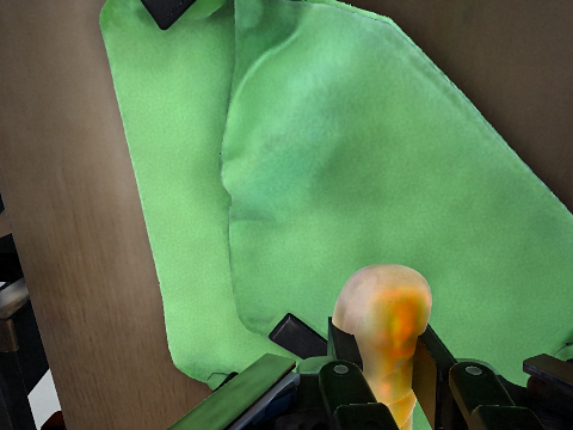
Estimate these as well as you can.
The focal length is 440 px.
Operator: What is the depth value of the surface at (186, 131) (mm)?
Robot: Maybe 188 mm.
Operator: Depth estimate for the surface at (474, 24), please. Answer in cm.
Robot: Estimated at 16.9 cm.
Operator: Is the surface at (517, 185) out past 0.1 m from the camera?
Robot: Yes.
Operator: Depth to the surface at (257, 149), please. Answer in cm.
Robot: 16.4 cm, roughly.
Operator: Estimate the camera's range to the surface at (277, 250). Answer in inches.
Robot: The surface at (277, 250) sits about 8.0 in away.
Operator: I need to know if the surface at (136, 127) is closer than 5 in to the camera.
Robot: No.
